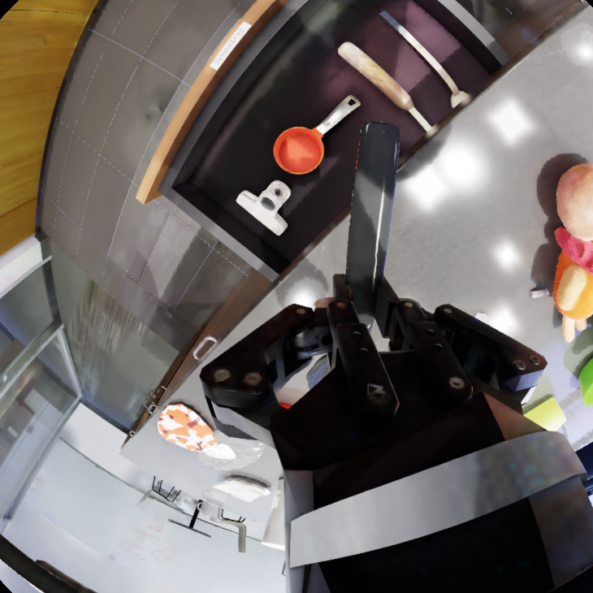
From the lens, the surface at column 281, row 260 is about forty-four centimetres away.
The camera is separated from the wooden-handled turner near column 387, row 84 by twenty-six centimetres.
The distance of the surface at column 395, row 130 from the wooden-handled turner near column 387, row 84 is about twenty-five centimetres.
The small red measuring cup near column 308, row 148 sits thirty-four centimetres from the camera.
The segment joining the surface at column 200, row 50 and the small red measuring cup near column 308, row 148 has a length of one hundred nine centimetres.
